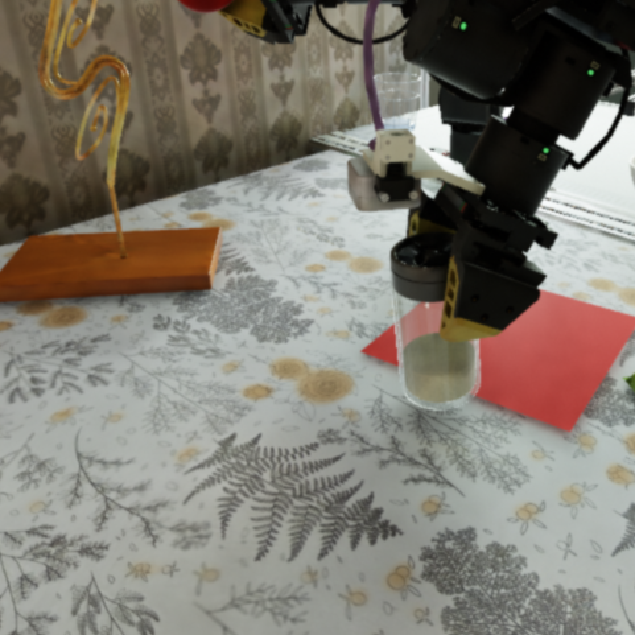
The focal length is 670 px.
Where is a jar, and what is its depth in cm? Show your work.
Position in the image: (431, 366)
Edge pixels: (397, 350), (479, 342)
Size in pixels = sqrt((479 - 397)**2 + (350 - 342)**2) = 82 px
Real size ~ 5.9 cm
Depth = focal length * real size / size in pixels = 670 * 5.9 / 82 = 48.2 cm
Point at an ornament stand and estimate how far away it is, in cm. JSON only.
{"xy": [193, 264], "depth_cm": 70.7}
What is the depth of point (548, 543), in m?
0.420
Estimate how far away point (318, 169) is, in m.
1.033
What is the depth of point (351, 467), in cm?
47.6
